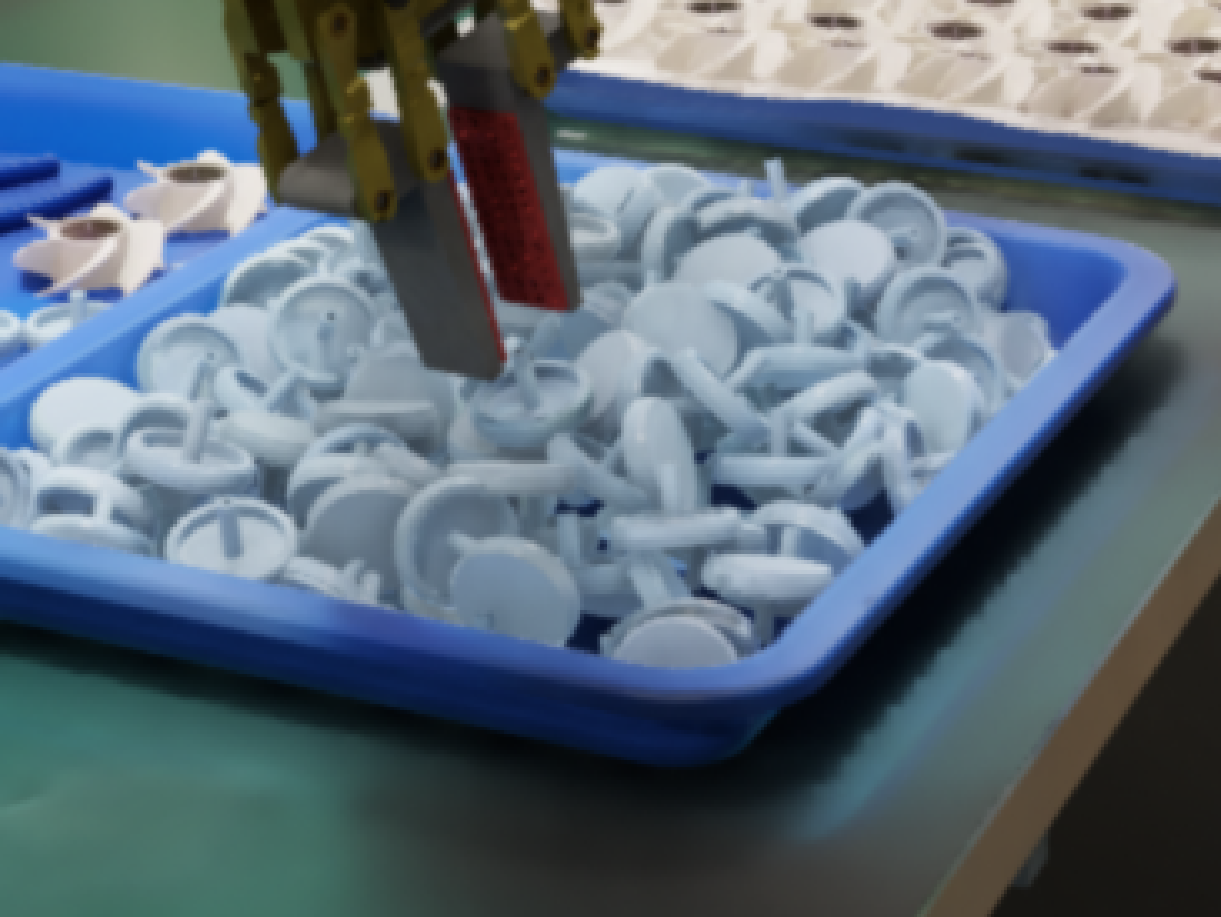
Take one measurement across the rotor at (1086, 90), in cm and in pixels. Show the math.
Physical size: about 4.3 cm
Edges: (1040, 90), (1164, 90)
Apparent size = 1164 - 1040 = 124 px
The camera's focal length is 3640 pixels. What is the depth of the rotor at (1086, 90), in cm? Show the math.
Distance = focal length * physical size / apparent size = 3640 * 4.3 / 124 = 126.2 cm
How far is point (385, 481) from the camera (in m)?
0.88
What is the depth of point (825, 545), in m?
0.91
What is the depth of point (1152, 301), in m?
1.05
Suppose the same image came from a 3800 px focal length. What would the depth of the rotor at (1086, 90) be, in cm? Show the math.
Distance = focal length * physical size / apparent size = 3800 * 4.3 / 124 = 131.8 cm
